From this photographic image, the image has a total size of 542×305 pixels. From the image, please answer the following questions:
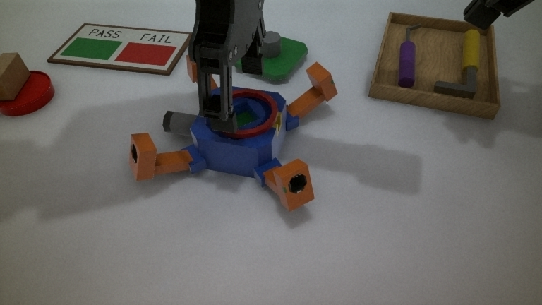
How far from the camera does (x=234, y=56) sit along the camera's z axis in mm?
239

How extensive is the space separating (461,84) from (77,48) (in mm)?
441

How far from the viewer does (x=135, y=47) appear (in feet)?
1.519

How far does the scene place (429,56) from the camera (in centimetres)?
43.0

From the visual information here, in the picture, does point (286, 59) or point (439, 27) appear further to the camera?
point (439, 27)

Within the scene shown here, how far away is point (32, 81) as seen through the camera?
0.411m

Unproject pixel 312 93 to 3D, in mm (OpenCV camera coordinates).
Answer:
(40, -56, 358)

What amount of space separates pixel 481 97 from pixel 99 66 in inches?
16.42

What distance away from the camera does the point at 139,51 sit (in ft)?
1.501

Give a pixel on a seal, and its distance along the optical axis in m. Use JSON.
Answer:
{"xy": [260, 128], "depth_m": 0.304}

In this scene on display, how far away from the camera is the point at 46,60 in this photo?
0.451 metres

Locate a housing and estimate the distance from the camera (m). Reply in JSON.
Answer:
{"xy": [261, 161], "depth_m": 0.311}

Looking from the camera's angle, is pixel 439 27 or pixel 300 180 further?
pixel 439 27

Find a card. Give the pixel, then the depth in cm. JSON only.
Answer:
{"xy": [130, 51], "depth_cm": 45.7}

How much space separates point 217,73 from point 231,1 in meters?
0.043

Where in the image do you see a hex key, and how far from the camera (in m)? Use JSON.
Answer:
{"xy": [471, 34], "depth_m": 0.422}

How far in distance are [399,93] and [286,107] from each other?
0.376 feet

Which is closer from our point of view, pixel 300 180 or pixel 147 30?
pixel 300 180

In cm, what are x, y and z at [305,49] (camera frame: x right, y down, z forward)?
(3.9, -11.7, 43.2)

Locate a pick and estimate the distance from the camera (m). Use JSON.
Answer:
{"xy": [406, 48], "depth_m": 0.414}

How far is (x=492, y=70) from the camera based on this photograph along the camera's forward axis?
1.283ft

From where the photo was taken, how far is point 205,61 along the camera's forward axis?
0.244 metres
